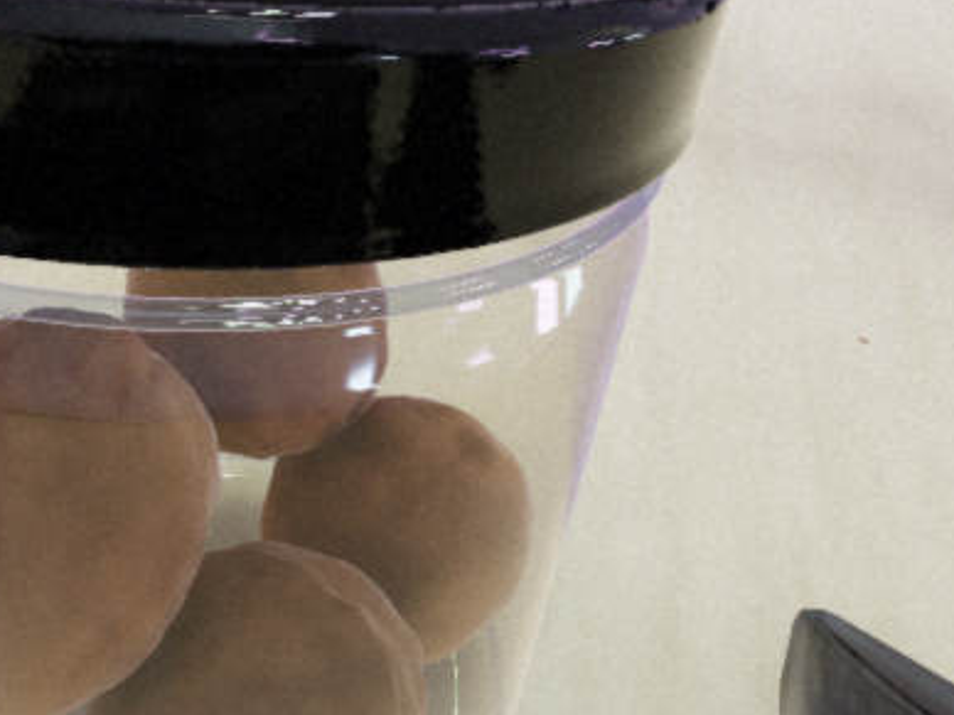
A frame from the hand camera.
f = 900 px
Camera distance of the point at 588,637 in millimeters? Number only.
Answer: 137
how far do the fingers have to go forward to get to the point at 952,128
(Unit: millimeters) Number only.
Answer: 278
Do you need to move left to be aligned with the point at 588,637?
Answer: No
Tell me which way, left or right, the TCP should go for the point at 952,128.
Answer: right
